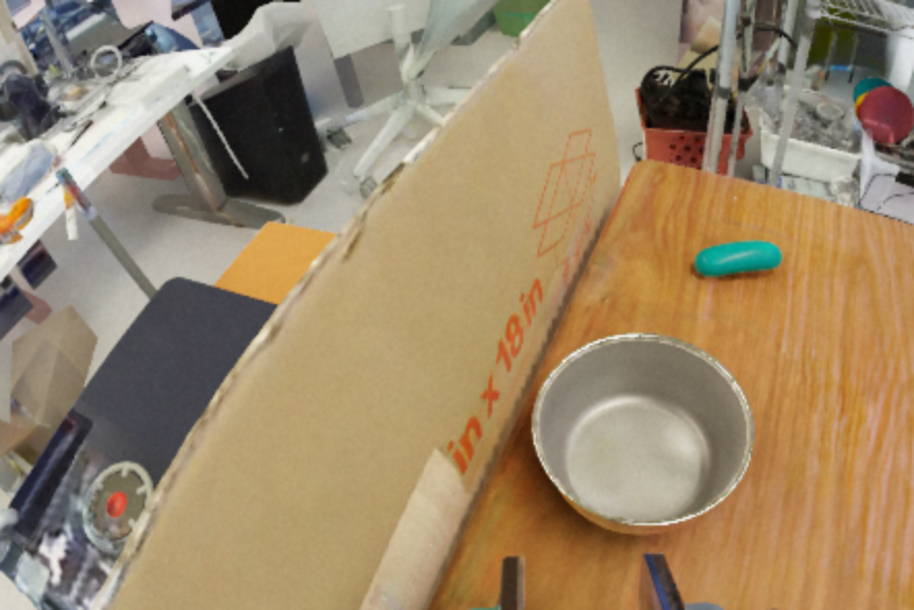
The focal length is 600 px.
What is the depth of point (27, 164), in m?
0.930
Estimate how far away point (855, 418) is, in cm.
35.2
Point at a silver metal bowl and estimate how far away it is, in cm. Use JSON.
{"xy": [652, 464], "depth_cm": 34.2}
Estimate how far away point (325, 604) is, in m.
0.247
